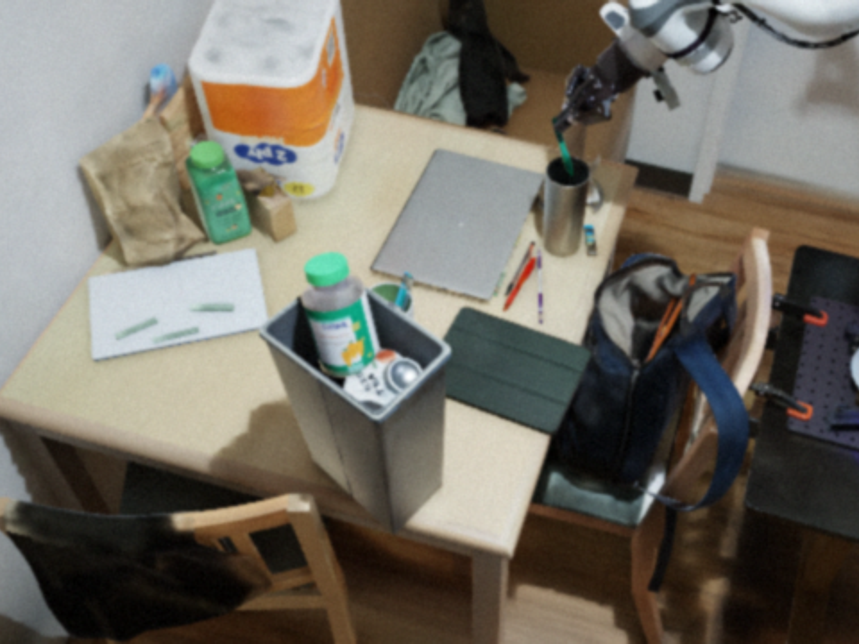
the brown paper bag near (111, 170) actual length ... 0.8 ft
farther object (the white rectangular slab near (229, 297) | the grey bin near (365, 457)) ... the white rectangular slab
the white rectangular slab near (229, 297) real-world length ... 1.0 ft
